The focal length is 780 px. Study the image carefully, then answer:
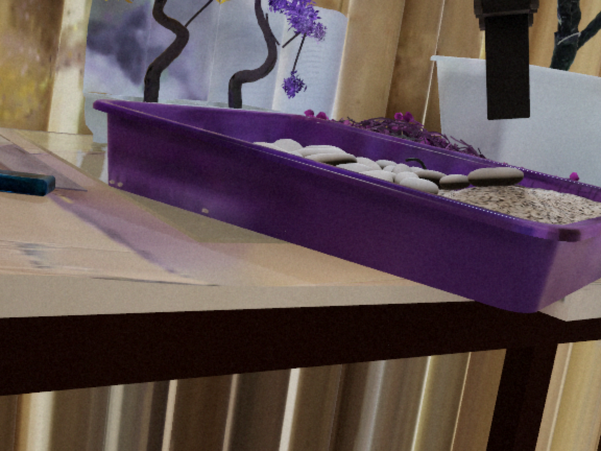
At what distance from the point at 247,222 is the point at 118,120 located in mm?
115

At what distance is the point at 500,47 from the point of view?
0.429 m

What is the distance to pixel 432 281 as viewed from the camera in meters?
0.350

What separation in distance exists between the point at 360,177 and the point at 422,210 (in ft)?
0.106

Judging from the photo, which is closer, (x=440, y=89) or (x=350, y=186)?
(x=350, y=186)

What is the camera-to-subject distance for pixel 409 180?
44.6 centimetres

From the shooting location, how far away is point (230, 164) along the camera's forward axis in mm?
417

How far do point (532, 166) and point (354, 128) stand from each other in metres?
0.268

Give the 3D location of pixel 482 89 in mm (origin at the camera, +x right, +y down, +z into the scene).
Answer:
(183, -137, 784)

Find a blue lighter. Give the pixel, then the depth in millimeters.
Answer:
(19, 185), 414 millimeters

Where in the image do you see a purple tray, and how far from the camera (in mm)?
(185, 140), 435 mm

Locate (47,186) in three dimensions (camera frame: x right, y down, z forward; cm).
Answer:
(-13.6, -2.1, 41.8)

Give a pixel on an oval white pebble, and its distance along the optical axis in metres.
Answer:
(483, 179), 0.470 metres

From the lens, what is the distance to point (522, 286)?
325 mm

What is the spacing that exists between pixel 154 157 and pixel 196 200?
4.0 cm

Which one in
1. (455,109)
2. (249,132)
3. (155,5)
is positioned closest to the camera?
(249,132)

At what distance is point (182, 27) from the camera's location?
0.709m

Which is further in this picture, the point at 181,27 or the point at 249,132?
the point at 181,27

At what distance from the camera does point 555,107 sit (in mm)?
784

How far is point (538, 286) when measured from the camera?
32.7cm
